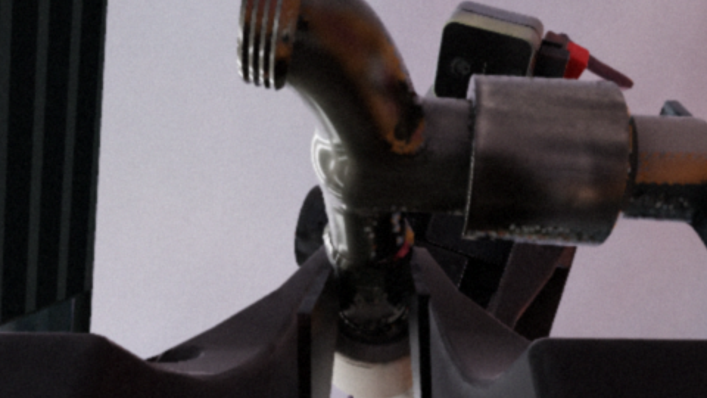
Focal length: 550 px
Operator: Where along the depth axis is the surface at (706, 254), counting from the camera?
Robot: Maybe 0.643 m.
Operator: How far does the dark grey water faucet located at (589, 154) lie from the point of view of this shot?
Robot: Somewhere near 0.082 m.
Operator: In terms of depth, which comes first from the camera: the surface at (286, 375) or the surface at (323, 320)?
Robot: That's the surface at (286, 375).
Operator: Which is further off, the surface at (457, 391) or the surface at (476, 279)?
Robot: The farther one is the surface at (476, 279).
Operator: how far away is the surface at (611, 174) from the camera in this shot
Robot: I'd say 0.081 m.
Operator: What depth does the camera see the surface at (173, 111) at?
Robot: Roughly 0.820 m.
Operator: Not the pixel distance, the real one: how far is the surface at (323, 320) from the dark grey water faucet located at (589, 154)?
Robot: Looks like 0.061 m.
